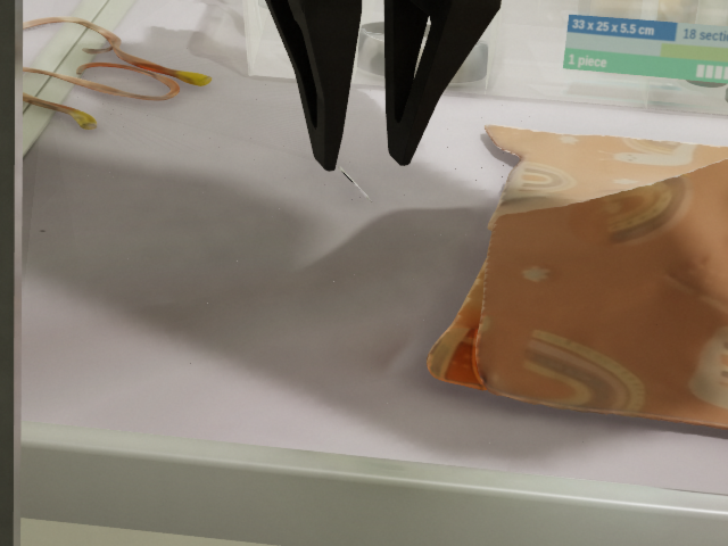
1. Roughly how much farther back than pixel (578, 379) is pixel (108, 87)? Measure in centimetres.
23.1 cm
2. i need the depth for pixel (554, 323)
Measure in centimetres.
66.2 cm
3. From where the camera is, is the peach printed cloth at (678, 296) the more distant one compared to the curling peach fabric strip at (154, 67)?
no
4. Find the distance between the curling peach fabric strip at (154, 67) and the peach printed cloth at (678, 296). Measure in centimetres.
30.3 cm
